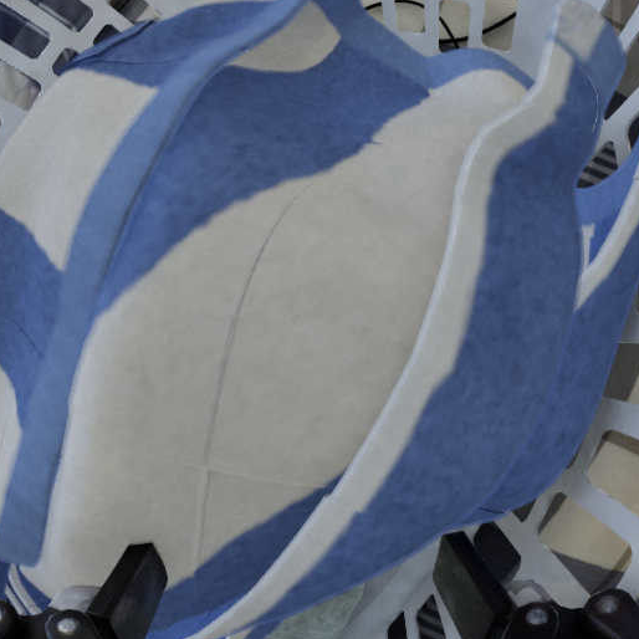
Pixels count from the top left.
Operator: Required end-effector translation to the spot at pixel (425,618)?
Robot: Right: 3.4 inches; down: 5.6 inches; forward: 2.4 inches.
